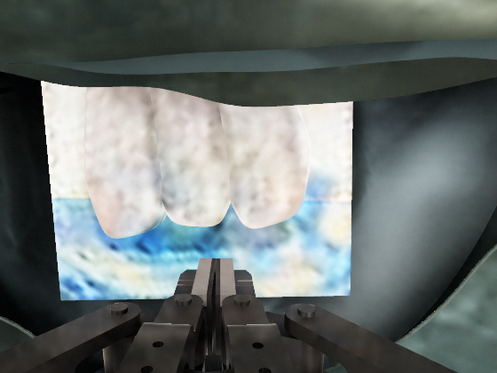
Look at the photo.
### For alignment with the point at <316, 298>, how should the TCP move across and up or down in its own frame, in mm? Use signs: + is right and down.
47, 18

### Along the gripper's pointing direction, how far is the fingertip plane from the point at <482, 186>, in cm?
3.2

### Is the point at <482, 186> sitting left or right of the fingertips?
right

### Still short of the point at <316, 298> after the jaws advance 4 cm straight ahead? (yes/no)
no

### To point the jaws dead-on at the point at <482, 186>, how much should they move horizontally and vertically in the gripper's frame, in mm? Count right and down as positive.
118, -36

